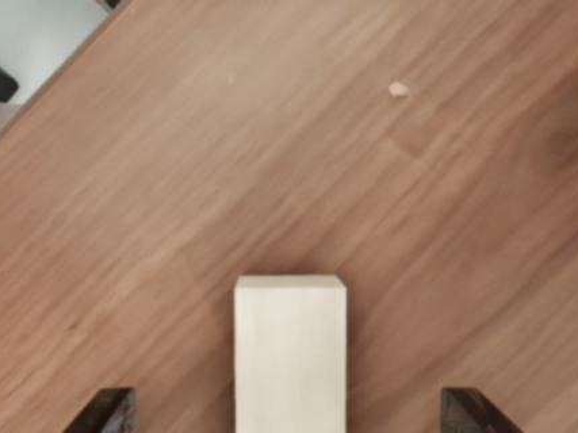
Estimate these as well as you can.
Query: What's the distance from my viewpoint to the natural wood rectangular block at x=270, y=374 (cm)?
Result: 9.1
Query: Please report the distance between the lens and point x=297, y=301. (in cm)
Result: 9.0
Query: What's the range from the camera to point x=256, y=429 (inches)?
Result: 3.6
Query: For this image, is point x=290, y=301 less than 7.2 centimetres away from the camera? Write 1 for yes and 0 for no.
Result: 0
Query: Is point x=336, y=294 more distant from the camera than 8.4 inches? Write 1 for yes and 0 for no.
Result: 0
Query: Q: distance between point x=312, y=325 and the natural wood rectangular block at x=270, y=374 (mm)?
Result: 17
